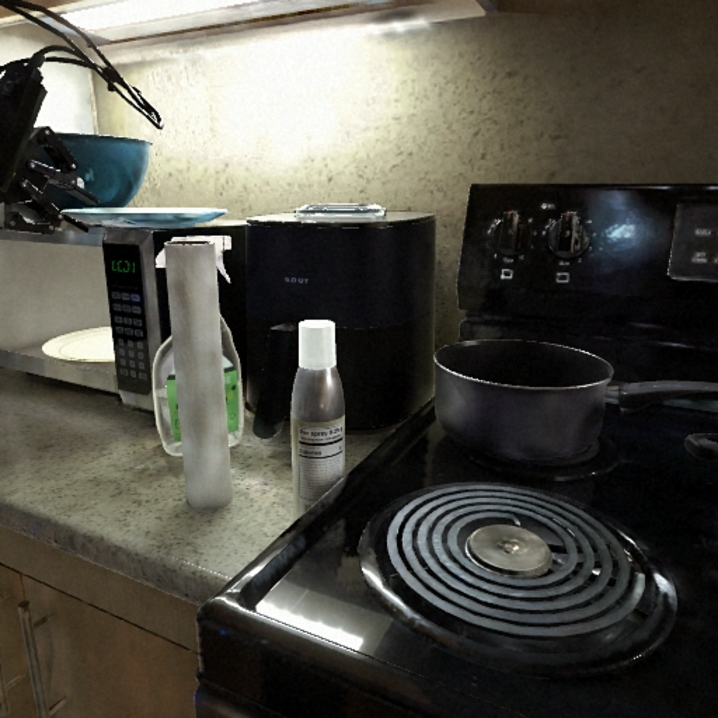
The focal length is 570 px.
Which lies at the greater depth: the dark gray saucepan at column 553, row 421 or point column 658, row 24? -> Point column 658, row 24.
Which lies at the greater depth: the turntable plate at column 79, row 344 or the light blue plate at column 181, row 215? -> The turntable plate.
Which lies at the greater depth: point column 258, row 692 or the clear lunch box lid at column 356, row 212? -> The clear lunch box lid at column 356, row 212.
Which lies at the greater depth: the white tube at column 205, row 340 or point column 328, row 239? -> Point column 328, row 239.
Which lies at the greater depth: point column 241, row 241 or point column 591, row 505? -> Point column 241, row 241.
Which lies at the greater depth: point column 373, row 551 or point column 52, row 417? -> Point column 52, row 417.
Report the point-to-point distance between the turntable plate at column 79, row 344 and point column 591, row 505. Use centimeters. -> 92.2 cm.
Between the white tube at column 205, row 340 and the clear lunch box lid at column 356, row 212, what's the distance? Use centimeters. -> 31.9 cm.
